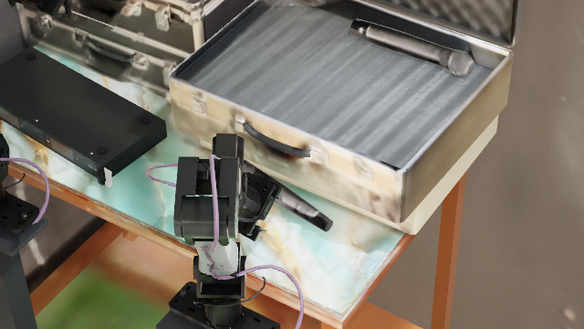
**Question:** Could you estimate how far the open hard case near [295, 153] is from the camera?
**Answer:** about 7.1 ft

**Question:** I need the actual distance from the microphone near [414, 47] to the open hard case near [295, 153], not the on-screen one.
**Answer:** about 1.2 ft

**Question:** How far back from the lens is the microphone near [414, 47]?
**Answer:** about 7.7 ft

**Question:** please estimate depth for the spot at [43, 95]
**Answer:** about 8.3 ft

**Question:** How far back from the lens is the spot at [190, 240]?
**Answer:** about 5.8 ft

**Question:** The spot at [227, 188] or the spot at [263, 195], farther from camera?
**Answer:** the spot at [263, 195]

